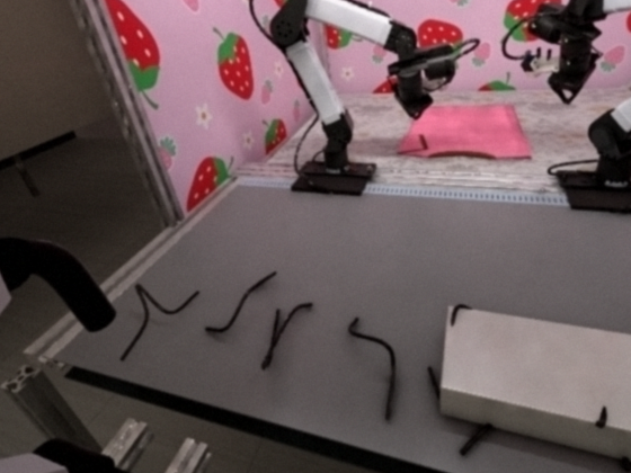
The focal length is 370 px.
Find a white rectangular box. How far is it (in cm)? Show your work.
Position in the image: (489, 348)
Endpoints: (546, 440), (575, 325)
Size in the image = √((575 - 546)² + (440 - 325)²) = 119 px
True size ≈ 13.3 cm
Depth = focal length × true size / size in the image = 370 × 13.3 / 119 = 41.4 cm
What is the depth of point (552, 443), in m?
0.394
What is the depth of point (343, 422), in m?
0.435
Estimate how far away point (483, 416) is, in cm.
40.8
